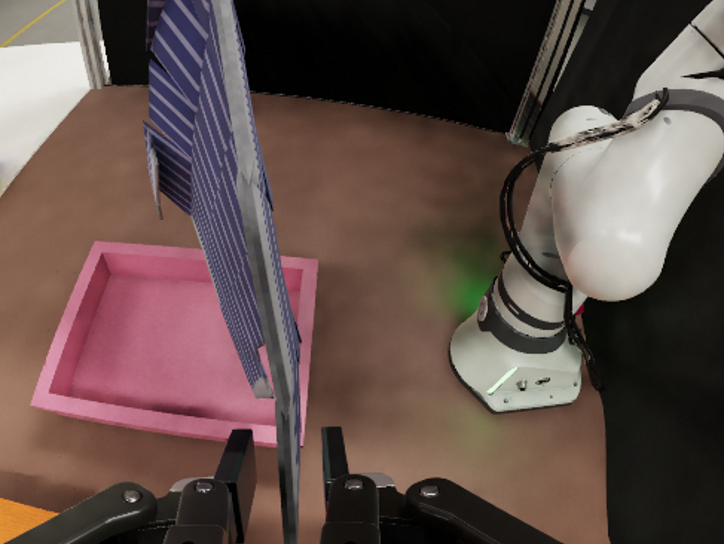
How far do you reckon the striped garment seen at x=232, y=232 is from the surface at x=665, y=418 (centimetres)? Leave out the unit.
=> 57.9
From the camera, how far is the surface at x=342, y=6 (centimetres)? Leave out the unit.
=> 94.3
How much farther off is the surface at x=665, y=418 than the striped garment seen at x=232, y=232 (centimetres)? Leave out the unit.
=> 17.0
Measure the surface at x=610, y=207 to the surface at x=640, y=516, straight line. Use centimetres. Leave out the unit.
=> 43.2
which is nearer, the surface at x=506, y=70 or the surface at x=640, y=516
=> surface at x=640, y=516
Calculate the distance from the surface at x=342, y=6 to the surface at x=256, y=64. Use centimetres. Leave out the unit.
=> 25.9
